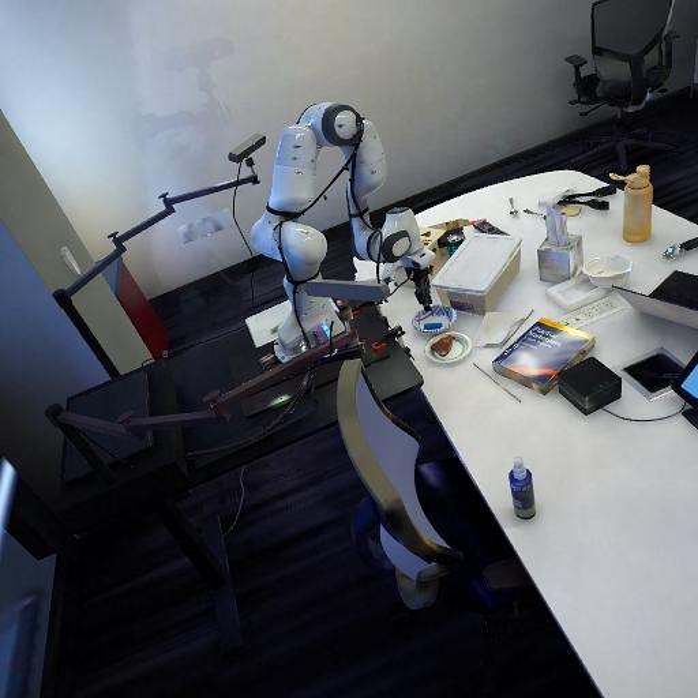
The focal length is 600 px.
the container at x=471, y=259 rearward offset from the black electronic box at x=597, y=383:
0.50 m
excess range of the yellow water bottle at x=635, y=232 relative to the chair at x=445, y=530:
0.36 m
true distance the blue book at x=570, y=345 to the laptop at x=675, y=297:
0.39 m
depth to the blue book at x=570, y=345:
1.75 m
farther one between point x=646, y=218 and point x=296, y=127:
point x=646, y=218
farther of point x=62, y=281 and the laptop at x=675, y=297:
point x=62, y=281
